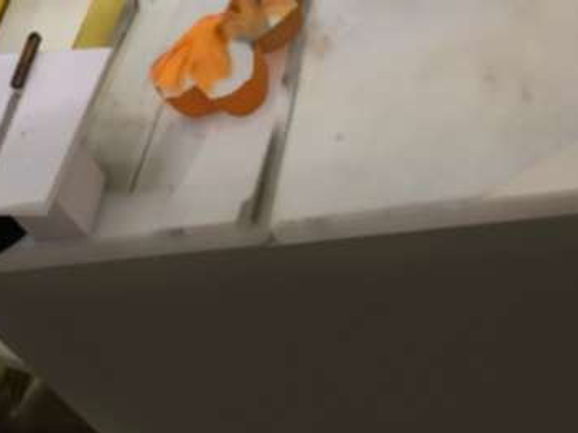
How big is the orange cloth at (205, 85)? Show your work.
True span ≈ 15.1 cm
Endpoints: (178, 111), (253, 40)
Span in the image = √((253 - 178)² + (111 - 40)²) = 103 px
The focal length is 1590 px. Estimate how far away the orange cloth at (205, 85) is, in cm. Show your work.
Distance = focal length · true span / span in the image = 1590 · 15.1 / 103 = 233.1 cm
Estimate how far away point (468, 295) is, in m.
2.25
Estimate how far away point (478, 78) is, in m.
2.16
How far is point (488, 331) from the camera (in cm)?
233.1
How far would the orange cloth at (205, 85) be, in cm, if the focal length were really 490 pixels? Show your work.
Distance = focal length · true span / span in the image = 490 · 15.1 / 103 = 71.8 cm
